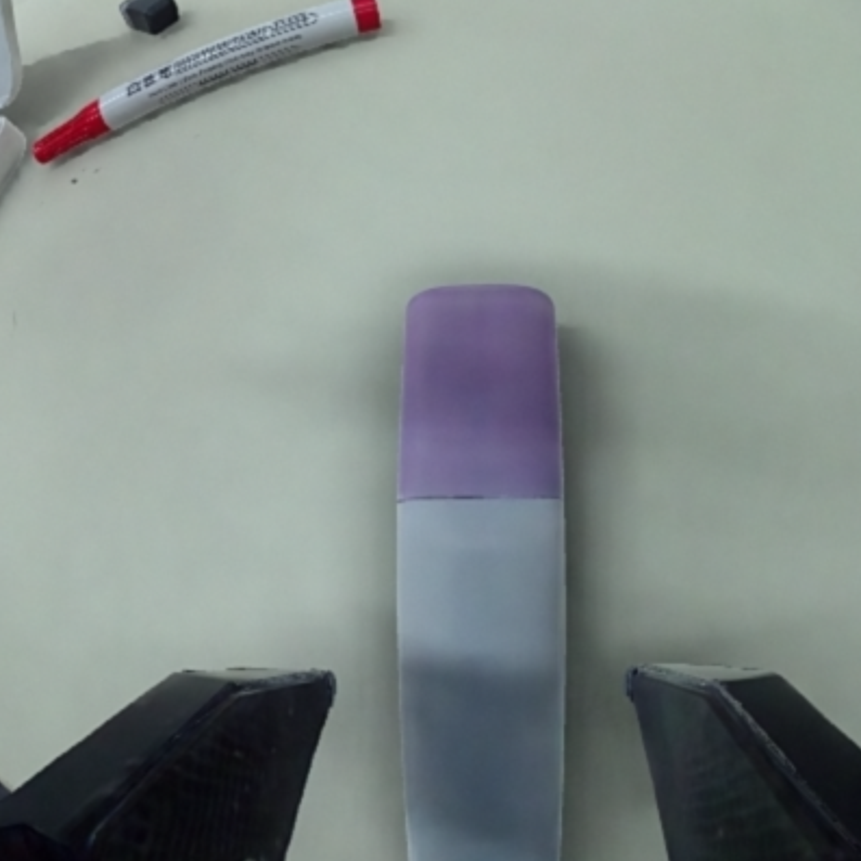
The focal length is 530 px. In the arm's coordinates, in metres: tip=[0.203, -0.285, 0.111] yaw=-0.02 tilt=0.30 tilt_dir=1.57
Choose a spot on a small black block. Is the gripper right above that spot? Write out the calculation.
Small black block: at (139, 16)
Going straight down, the gripper lands at: (481, 669)
Error right in the image ≈ -0.144 m
Error up in the image ≈ 0.220 m
Image right, in the arm's axes = (cos(yaw), sin(yaw)) = (cos(-0.02), sin(-0.02)) = (1.000, -0.020)
Image up, in the arm's axes = (-sin(yaw), cos(yaw)) = (0.020, 1.000)
Move = error right · image right + error up · image up = -0.144 · (1.000, -0.020) + 0.220 · (0.020, 1.000) = (-0.140, 0.223) m
New position = tip + move = (0.203, -0.285) + (-0.140, 0.223) = (0.063, -0.062) m
Length of the move = √((-0.140)² + 0.223²) = 0.263 m
Lined up (within 0.02 m)? 0.263 ≥ 0.02, so no
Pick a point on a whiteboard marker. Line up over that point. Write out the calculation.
Whiteboard marker: at (239, 44)
Going straight down, the gripper lands at: (481, 669)
Error right in the image ≈ -0.076 m
Error up in the image ≈ 0.168 m
Image right, in the arm's axes = (cos(yaw), sin(yaw)) = (cos(-0.02), sin(-0.02)) = (1.000, -0.020)
Image up, in the arm's axes = (-sin(yaw), cos(yaw)) = (0.020, 1.000)
Move = error right · image right + error up · image up = -0.076 · (1.000, -0.020) + 0.168 · (0.020, 1.000) = (-0.073, 0.170) m
New position = tip + move = (0.203, -0.285) + (-0.073, 0.170) = (0.130, -0.115) m
Length of the move = √((-0.073)² + 0.170²) = 0.185 m
Lined up already (within 0.02 m)? 0.185 ≥ 0.02, so no
